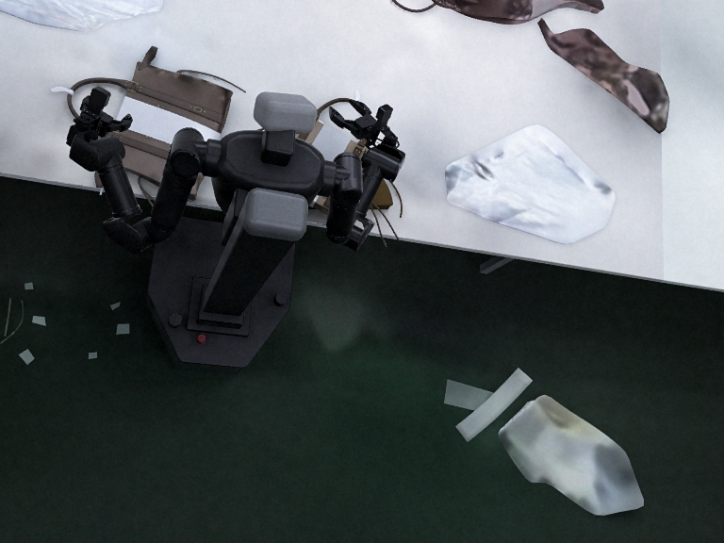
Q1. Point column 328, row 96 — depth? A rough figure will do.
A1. 9 feet

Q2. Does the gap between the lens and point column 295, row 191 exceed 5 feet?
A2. Yes

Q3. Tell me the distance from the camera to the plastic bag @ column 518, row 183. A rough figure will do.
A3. 9 feet

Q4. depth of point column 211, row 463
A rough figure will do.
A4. 10 feet

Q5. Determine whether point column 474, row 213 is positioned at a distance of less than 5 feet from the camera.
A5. No

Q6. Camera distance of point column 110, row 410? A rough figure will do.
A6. 9 feet

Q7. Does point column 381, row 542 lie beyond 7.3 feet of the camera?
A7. Yes

